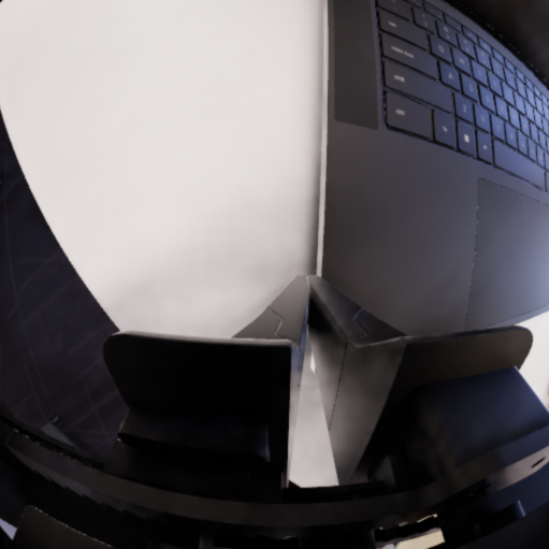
The surface at <442, 361> or the surface at <110, 193>, which one's closer?
A. the surface at <110, 193>
B. the surface at <442, 361>
Answer: B. the surface at <442, 361>
What's the z-distance of the surface at <73, 105> from the camera?
A. 80 millimetres
B. 373 millimetres
C. 804 millimetres
D. 173 millimetres
Answer: A. 80 millimetres
How far back from the lens is the surface at <437, 6>?
A. 65 millimetres
B. 95 millimetres
Answer: B. 95 millimetres
Is the camera more than 200 millimetres away from the surface at <144, 115>?
A. No
B. Yes
Answer: A. No
What is the depth value of the surface at <199, 188>?
A. 48 millimetres
B. 452 millimetres
C. 101 millimetres
D. 214 millimetres
Answer: C. 101 millimetres
